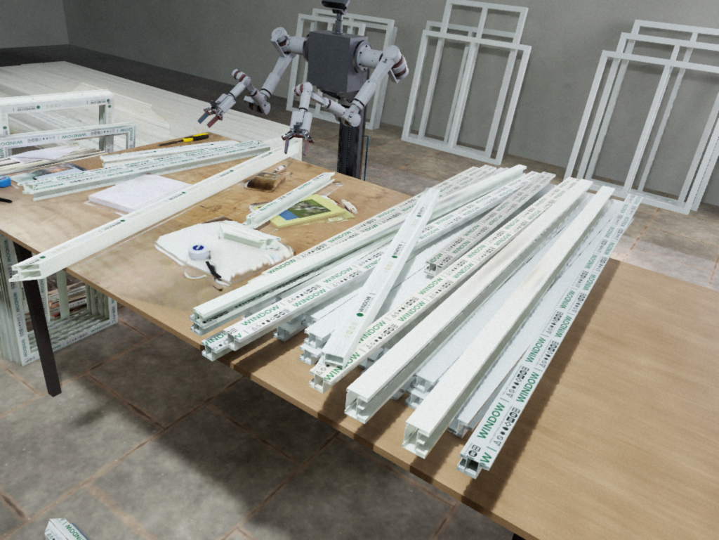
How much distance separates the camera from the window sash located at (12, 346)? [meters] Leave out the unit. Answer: 2.69
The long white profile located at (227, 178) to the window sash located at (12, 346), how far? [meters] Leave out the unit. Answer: 1.39
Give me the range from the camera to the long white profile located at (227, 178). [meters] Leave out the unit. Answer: 2.29
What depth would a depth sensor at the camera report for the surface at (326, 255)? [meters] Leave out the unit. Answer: 1.54
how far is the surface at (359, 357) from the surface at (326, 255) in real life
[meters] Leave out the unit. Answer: 0.45
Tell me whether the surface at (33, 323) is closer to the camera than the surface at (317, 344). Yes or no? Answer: no
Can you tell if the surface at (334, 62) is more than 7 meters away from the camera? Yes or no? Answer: no
